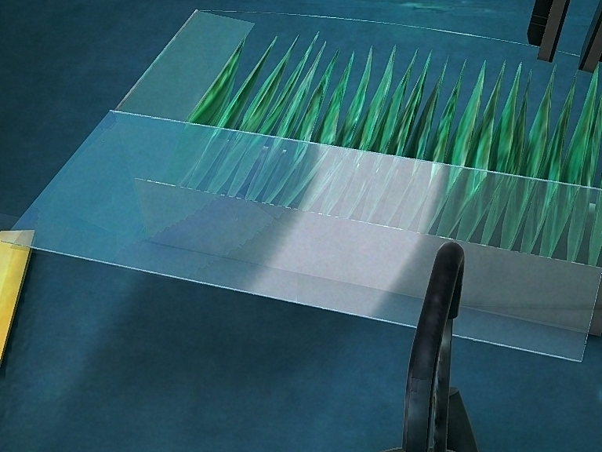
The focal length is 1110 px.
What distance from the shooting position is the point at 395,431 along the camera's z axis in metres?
0.491

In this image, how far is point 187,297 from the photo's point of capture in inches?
22.18

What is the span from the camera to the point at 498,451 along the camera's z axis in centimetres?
47.8

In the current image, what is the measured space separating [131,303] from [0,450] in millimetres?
101

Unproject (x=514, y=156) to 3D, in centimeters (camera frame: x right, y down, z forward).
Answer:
(9.9, -3.2, 51.3)

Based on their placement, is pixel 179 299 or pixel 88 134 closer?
pixel 179 299

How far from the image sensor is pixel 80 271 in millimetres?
584

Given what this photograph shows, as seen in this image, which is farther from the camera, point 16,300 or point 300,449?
point 16,300

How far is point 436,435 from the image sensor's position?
39.4 cm

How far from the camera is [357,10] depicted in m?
0.753

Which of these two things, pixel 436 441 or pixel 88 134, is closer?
pixel 436 441

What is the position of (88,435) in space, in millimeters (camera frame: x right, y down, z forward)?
(-97, 95, 504)

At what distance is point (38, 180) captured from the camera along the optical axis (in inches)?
25.37

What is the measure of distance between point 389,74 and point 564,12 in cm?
11.2

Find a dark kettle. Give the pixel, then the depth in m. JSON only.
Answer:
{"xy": [448, 422], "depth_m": 0.421}

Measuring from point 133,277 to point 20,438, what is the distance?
0.355 ft

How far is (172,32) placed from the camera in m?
0.752

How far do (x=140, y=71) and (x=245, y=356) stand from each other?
26.2 cm
